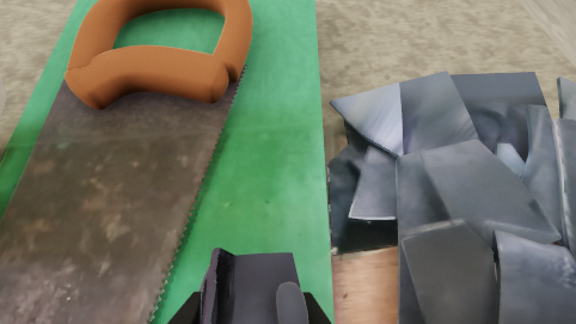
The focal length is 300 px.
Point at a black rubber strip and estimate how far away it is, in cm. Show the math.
Pixel: (253, 293)
Edge pixels: (200, 302), (307, 308)
Size in pixels = √((307 - 200)² + (308 - 302)²) = 107 px
True size ≈ 4.1 cm
Distance from the camera = focal length × true size / size in pixels = 300 × 4.1 / 107 = 11.5 cm
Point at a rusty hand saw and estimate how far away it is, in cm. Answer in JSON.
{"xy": [114, 130], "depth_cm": 21.8}
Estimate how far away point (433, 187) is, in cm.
16.1
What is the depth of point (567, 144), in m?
0.149
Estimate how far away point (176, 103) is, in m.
0.230
